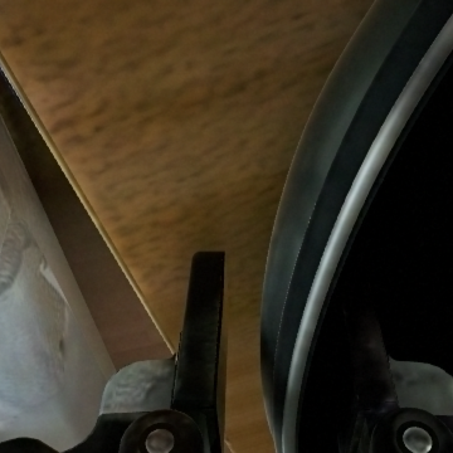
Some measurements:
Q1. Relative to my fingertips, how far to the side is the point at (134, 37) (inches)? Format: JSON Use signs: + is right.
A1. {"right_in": -1.0}

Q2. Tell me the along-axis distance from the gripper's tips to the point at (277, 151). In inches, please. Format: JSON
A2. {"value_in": 0.4}

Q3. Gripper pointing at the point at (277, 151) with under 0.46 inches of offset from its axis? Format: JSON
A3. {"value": false}

